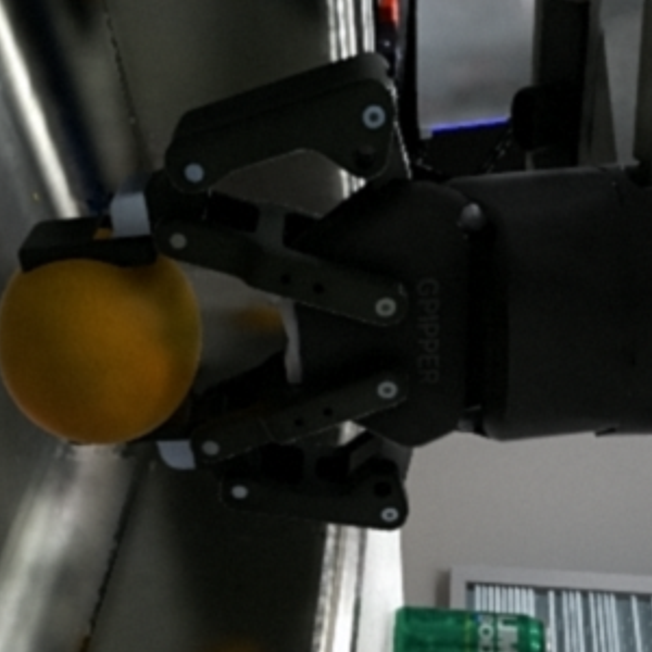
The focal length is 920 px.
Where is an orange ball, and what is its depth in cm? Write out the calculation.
Location: (101, 335)
Endpoints: (93, 261), (106, 445)
Span in the image = √((106 - 93)² + (445 - 261)²) = 184 px
Physical span ≈ 5.2 cm
Distance from the camera = focal length × physical span / span in the image = 920 × 5.2 / 184 = 26.0 cm
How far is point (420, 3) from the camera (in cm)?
77.6
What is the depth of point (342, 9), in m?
0.35
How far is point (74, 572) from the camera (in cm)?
37.4
